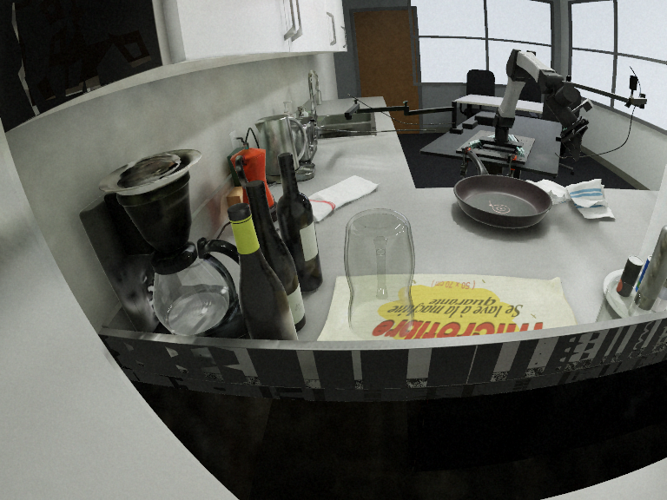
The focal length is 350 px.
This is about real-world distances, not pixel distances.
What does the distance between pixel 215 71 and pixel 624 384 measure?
1.698m

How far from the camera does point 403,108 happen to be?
5.034 feet

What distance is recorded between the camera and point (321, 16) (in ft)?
4.271

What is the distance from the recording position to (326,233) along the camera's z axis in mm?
965

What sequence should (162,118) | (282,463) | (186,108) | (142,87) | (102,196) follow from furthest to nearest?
1. (282,463)
2. (186,108)
3. (162,118)
4. (142,87)
5. (102,196)

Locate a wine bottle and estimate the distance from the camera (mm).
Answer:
(297, 227), 667 mm

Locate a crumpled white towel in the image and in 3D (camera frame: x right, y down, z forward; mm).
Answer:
(584, 199), at (830, -168, 929)

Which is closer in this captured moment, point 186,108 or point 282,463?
point 186,108

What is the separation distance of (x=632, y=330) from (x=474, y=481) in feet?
3.270

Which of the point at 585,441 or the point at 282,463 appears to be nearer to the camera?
the point at 585,441

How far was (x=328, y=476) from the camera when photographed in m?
1.191

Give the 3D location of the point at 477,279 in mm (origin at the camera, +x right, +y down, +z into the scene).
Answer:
(316, 64, 714)

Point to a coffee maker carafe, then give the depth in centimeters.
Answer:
[179,307], 56.2 centimeters

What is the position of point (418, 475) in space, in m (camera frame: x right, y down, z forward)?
(0.337, 0.897, 1.147)

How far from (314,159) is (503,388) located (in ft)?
4.309

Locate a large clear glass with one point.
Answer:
(366, 275)

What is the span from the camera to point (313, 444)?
4.354ft

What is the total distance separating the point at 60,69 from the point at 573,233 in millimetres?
1174

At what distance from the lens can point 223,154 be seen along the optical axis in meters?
1.147

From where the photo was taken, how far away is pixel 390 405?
4.776 feet

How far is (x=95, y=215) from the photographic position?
1.556 feet
